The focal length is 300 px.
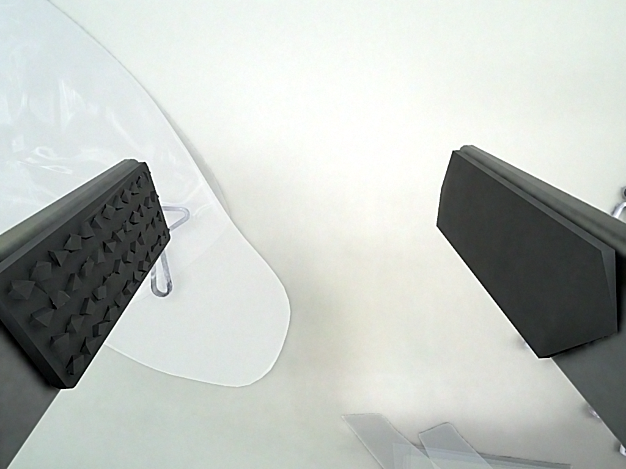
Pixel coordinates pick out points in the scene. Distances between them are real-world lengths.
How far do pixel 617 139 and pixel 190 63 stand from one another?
266 millimetres

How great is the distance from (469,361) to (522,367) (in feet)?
0.141

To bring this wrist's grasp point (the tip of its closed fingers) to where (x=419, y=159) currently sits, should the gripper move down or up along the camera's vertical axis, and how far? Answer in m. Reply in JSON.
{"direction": "up", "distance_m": 0.036}

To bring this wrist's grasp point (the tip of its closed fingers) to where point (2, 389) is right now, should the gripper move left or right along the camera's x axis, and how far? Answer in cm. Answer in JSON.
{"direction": "left", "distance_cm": 4.1}

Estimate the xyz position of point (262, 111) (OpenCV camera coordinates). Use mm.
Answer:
(-31, -75, 185)

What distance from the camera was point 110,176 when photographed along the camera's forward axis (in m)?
0.071

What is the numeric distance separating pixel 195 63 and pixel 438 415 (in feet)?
1.010

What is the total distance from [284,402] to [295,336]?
6.1cm

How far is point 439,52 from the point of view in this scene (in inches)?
6.96

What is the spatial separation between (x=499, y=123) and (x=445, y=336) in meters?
0.151

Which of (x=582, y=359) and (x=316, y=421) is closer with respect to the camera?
(x=582, y=359)

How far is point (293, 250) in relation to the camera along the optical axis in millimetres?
209

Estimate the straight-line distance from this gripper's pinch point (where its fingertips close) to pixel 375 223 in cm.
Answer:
12.3

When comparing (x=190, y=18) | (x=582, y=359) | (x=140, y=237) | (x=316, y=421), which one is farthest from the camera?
(x=316, y=421)

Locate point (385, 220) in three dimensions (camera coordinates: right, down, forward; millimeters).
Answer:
(48, -9, 203)

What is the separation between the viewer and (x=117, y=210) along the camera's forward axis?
6.8cm

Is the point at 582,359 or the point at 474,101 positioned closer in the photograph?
the point at 582,359

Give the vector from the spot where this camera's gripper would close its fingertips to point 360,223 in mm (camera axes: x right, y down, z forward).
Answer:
(35, 4, 114)

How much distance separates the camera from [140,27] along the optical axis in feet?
0.567

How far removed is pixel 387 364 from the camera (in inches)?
9.19

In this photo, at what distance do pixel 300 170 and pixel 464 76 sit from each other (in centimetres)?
11.2

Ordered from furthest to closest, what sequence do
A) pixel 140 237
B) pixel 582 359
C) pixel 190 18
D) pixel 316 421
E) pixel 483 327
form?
pixel 316 421
pixel 483 327
pixel 190 18
pixel 140 237
pixel 582 359

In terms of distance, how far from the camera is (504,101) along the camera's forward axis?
0.604 feet

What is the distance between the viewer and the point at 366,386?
239 mm

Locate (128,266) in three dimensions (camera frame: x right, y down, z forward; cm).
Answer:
(-4.3, 0.7, 7.1)

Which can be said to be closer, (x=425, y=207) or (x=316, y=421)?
(x=425, y=207)

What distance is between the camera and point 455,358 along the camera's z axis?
0.232 m
